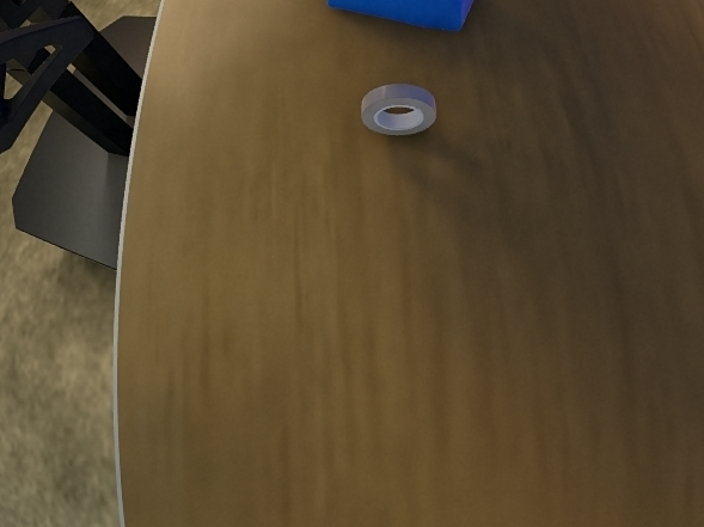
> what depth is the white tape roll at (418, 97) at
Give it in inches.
10.9
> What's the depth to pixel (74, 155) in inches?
40.6
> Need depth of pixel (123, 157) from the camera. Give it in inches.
39.4
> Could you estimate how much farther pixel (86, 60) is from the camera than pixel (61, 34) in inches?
23.8
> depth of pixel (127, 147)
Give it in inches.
38.0
